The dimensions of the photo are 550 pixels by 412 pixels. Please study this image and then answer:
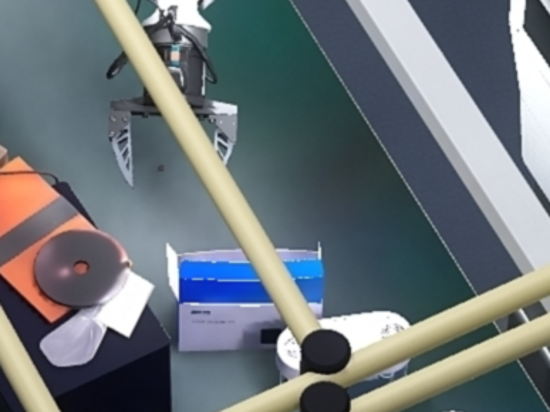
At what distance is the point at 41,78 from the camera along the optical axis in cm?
476.8

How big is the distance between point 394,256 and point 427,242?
0.046 meters

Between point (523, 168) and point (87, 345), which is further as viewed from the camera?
point (523, 168)

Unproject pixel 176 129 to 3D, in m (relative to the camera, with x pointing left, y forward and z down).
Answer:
(0.096, 3.718, -0.075)

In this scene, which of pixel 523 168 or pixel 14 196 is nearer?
pixel 14 196

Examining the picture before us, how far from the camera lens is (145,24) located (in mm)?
4497

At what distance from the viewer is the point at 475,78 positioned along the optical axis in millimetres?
5721

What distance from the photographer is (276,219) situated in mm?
4646

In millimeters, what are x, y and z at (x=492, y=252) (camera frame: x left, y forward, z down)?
(-317, 5537, 67)

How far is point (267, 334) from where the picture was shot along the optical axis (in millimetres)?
4507

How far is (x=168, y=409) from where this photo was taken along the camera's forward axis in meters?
4.467

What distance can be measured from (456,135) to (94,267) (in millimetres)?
630

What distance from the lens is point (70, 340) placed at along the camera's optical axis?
4354 millimetres

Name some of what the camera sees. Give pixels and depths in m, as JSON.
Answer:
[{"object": "dark round disc", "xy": [97, 247], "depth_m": 4.419}, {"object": "orange box", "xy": [39, 213], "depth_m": 4.453}, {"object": "white paper sheet", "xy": [125, 316], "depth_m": 4.374}]

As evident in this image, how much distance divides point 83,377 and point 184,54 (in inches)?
16.28

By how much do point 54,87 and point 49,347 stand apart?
1.693ft

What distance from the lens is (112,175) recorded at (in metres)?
4.682
